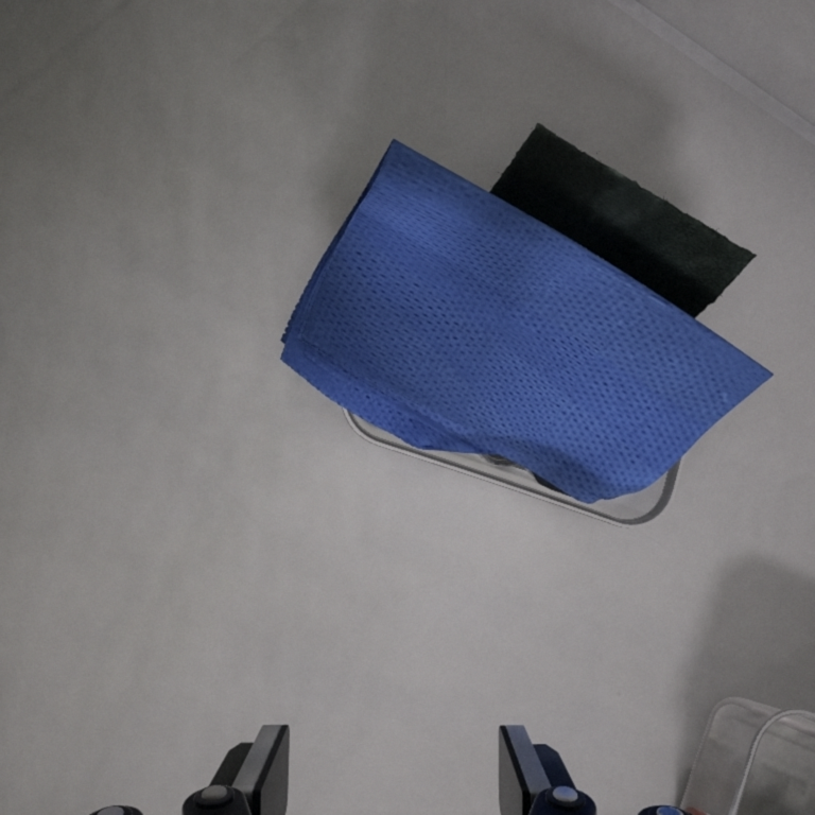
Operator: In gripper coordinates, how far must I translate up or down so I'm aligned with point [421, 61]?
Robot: Up 29.8 centimeters
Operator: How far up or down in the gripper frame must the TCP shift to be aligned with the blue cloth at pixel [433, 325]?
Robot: Up 13.6 centimeters
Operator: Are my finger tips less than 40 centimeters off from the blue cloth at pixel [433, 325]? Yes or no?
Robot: Yes
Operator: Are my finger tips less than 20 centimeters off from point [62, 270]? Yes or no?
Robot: No
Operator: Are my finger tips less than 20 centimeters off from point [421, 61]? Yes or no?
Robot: No
